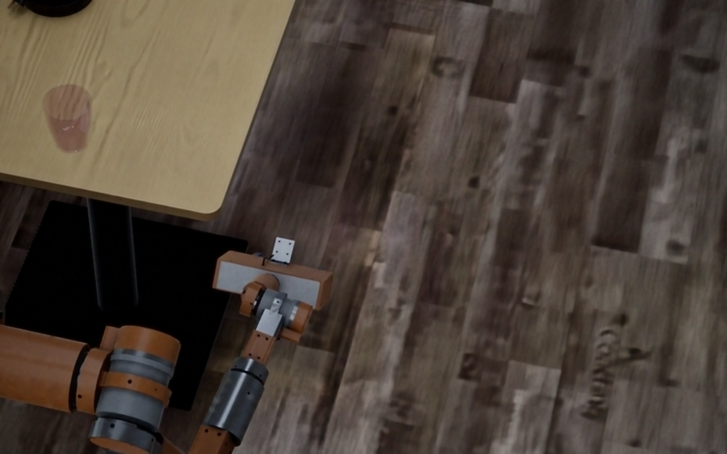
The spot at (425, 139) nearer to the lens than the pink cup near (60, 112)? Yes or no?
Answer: No
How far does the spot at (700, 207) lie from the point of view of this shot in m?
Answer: About 4.45m
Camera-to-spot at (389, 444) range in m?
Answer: About 4.08m
